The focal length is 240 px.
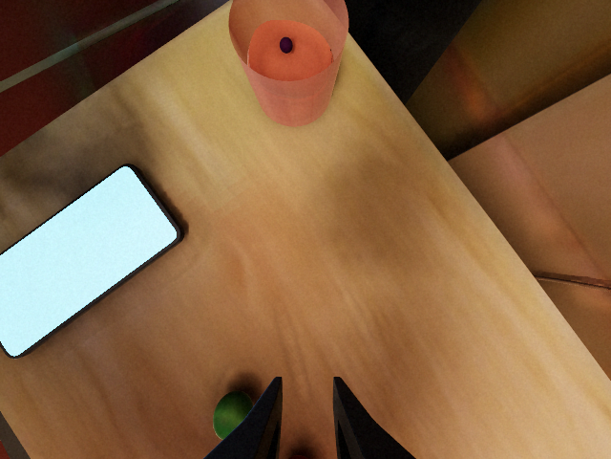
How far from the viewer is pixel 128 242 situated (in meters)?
0.18

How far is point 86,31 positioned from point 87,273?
1225mm

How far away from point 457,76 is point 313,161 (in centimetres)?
52.5

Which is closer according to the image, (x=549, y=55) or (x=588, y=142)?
(x=588, y=142)

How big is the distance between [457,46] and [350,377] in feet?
2.05

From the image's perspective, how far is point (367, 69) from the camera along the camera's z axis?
7.83 inches

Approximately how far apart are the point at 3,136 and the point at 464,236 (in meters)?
1.44

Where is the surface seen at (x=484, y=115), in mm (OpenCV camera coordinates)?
(366, -234, 501)

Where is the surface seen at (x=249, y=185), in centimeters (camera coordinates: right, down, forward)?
(-4.5, -3.5, 19.6)

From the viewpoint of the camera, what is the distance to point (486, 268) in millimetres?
193

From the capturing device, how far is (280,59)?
0.559 feet

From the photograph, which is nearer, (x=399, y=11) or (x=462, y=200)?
(x=462, y=200)

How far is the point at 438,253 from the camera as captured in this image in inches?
7.60

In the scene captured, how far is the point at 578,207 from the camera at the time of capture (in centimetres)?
33.6

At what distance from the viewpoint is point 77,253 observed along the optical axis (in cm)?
18.5

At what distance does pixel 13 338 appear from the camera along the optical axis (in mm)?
183

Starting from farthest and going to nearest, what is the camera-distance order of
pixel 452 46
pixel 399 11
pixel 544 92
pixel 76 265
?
pixel 452 46 → pixel 544 92 → pixel 399 11 → pixel 76 265

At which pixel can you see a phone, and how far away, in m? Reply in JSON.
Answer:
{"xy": [30, 306], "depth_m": 0.183}

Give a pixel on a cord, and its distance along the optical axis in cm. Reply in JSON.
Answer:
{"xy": [566, 282], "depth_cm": 38.8}
